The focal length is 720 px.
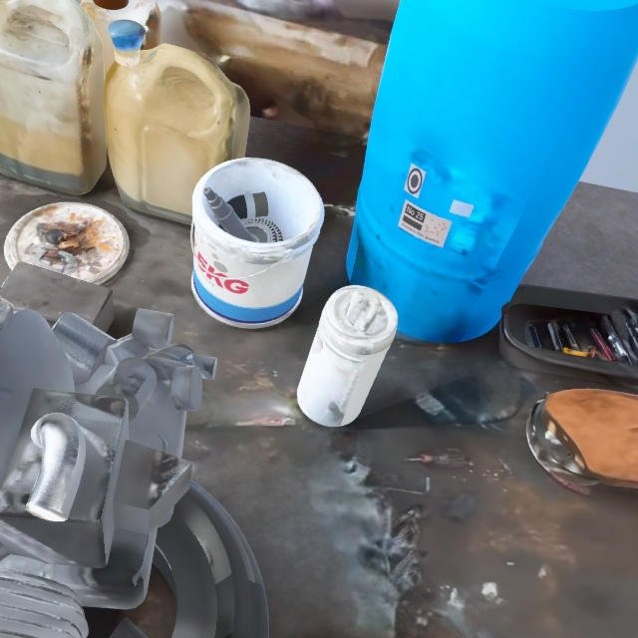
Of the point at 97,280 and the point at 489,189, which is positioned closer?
the point at 489,189

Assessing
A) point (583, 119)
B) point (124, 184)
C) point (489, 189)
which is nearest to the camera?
point (583, 119)

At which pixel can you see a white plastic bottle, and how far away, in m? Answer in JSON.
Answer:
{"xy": [352, 328], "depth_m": 0.902}

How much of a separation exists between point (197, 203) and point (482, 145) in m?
0.387

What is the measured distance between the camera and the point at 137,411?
655 mm

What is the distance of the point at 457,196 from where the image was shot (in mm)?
936

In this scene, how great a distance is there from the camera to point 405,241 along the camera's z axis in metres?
1.038

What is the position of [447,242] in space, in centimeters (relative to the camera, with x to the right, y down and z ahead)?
(17.8, -10.6, 100.2)

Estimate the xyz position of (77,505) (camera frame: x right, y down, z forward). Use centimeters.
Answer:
(-17.1, 13.2, 51.2)

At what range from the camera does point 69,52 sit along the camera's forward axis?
1.040 m

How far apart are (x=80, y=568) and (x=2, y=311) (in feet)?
0.706

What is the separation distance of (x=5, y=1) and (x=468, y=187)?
27.21 inches

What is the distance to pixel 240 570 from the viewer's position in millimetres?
790

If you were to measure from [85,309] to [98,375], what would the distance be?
1.000 ft

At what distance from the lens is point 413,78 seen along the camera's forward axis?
87.7 centimetres

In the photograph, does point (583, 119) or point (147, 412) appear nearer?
point (147, 412)

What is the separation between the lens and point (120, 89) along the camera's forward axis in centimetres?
106.6

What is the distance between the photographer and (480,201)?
36.74 inches
